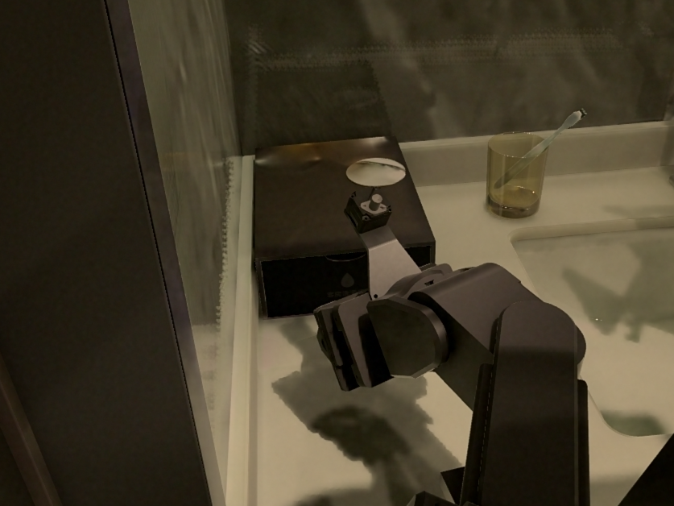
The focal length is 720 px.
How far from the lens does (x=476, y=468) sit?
13.43 inches

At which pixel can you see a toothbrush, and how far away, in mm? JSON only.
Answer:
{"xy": [573, 118], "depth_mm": 793}

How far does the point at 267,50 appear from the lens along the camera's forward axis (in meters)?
0.872

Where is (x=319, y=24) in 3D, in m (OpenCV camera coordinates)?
(-0.021, -0.272, 0.860)

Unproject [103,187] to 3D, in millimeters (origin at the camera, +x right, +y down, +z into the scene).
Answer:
(-91, -26, 280)

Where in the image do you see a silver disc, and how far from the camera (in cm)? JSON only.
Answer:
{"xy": [381, 166], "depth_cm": 85.5}

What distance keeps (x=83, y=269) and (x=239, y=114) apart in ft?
2.105

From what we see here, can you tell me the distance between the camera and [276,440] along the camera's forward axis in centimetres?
62.1

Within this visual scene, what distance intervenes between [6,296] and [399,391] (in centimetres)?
42.3

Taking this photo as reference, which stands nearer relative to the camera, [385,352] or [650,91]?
[385,352]

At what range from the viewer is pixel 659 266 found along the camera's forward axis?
94.2cm

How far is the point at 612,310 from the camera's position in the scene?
3.117 feet

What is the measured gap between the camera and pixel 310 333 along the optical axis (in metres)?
0.736

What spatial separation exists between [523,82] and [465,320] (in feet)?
1.908

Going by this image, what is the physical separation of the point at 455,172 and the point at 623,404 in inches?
14.02

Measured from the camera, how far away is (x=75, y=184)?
0.912 feet

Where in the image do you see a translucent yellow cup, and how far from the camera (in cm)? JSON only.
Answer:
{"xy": [505, 168], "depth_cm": 85.5}

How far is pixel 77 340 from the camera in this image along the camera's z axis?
320mm

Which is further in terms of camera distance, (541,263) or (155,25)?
(541,263)

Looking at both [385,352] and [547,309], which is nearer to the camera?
[547,309]
